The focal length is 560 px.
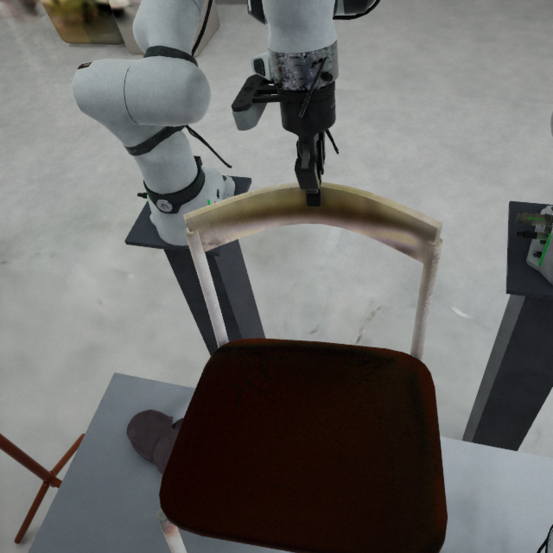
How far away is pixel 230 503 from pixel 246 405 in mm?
158

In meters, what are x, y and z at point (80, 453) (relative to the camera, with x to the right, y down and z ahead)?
(-0.471, 0.425, 1.342)

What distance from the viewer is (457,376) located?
7.019 feet

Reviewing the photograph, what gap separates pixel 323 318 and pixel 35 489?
1.294 meters

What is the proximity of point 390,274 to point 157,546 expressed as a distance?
1.613 m

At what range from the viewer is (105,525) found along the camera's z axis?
1228 millimetres

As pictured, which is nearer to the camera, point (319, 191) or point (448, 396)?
point (319, 191)

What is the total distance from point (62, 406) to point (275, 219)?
1769 millimetres

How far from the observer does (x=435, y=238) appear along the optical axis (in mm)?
758

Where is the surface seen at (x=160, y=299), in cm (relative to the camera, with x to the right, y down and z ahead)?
(-53.4, 10.5, 256.5)

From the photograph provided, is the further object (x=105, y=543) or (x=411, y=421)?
(x=105, y=543)

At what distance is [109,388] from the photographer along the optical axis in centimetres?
144.4

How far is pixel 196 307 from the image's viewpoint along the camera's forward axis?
1.497m

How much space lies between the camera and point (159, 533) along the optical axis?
120.3cm

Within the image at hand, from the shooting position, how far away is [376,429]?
32.33 inches

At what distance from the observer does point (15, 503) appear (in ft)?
6.741

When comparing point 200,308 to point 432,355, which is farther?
point 432,355

